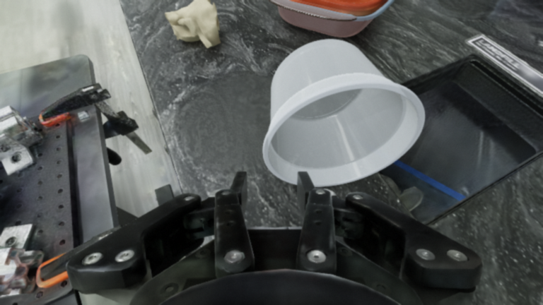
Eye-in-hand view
Tell me how to nudge the arm so it's aiming right at the translucent plastic tub @ x=349, y=109. Measure in cm. Roughly is fine. Digits only. Use signs: + is right and down.
8, -5
fingertips—the crumpled paper @ x=204, y=27 distance (cm)? Roughly is fine. Digits only.
24
Tell me whether the food container @ x=317, y=20 or pixel x=59, y=178 is closer to the end effector's fingertips.
food container @ x=317, y=20
